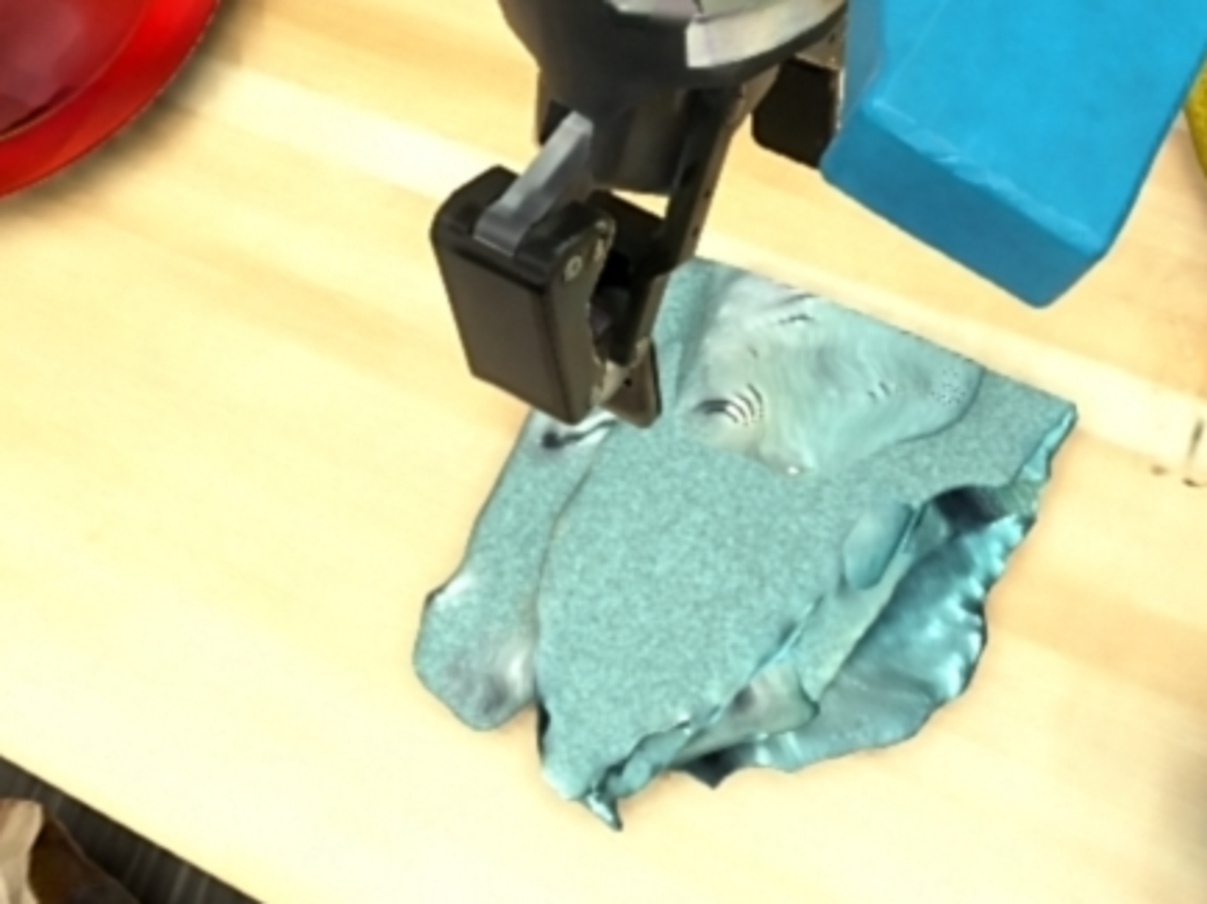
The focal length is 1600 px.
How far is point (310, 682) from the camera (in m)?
0.556
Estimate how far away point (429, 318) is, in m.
0.613
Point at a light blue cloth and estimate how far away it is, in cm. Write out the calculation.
Location: (844, 546)
Opposite edges: (500, 468), (974, 672)
Size in the image = sqrt((974 - 500)^2 + (672 - 468)^2) = 516 px
Physical size ≈ 17.4 cm
Distance = focal length * physical size / size in the image = 1600 * 17.4 / 516 = 54.0 cm
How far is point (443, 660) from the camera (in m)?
0.545
